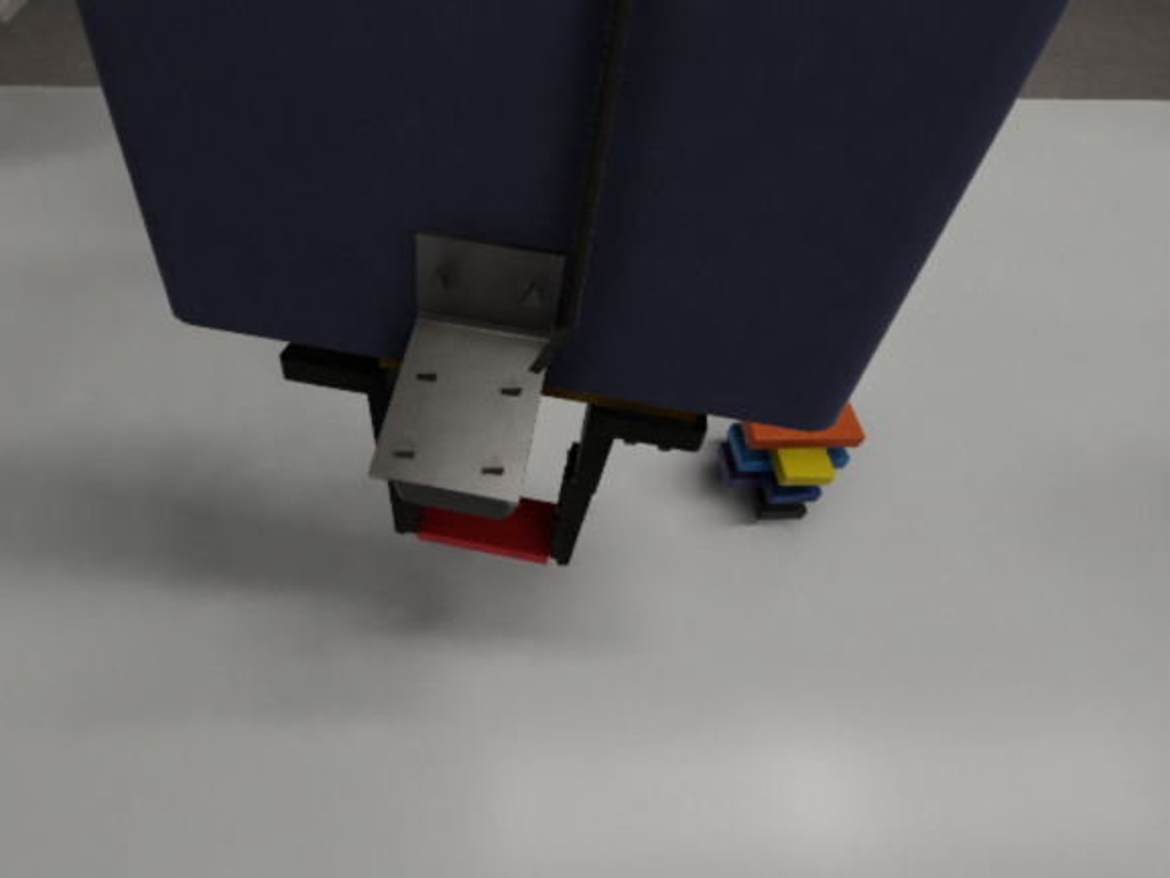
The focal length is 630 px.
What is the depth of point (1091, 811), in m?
0.20
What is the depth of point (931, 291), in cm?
34.7
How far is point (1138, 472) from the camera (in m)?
0.28
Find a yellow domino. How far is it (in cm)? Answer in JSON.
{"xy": [793, 462], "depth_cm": 23.7}
